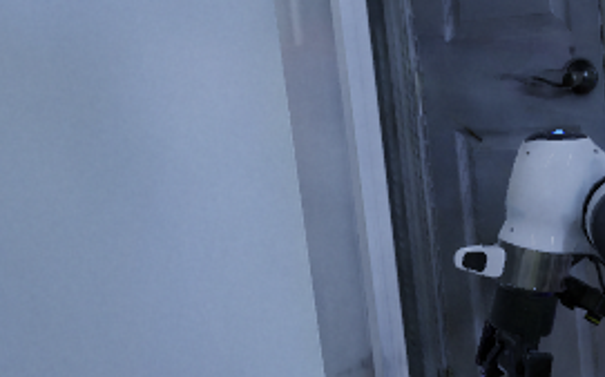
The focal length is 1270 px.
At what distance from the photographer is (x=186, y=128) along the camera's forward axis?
2.137 feet

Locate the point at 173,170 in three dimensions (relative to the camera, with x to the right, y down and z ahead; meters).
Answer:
(-0.064, -0.009, 0.645)

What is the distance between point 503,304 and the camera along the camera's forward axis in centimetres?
142.8

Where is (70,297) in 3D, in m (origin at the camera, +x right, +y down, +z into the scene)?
(-0.108, 0.052, 0.603)

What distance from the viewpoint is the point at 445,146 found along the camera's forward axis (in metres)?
2.655

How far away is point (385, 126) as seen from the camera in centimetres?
276.9

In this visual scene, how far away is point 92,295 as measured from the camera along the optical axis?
61.2 cm

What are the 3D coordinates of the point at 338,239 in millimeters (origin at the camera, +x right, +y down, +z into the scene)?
(43, 61, 1510)

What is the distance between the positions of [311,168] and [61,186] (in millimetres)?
886

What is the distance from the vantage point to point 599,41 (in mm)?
2347

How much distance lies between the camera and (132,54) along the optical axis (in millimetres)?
629

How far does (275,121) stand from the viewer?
0.694 metres

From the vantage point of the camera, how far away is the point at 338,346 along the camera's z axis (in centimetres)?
151.1
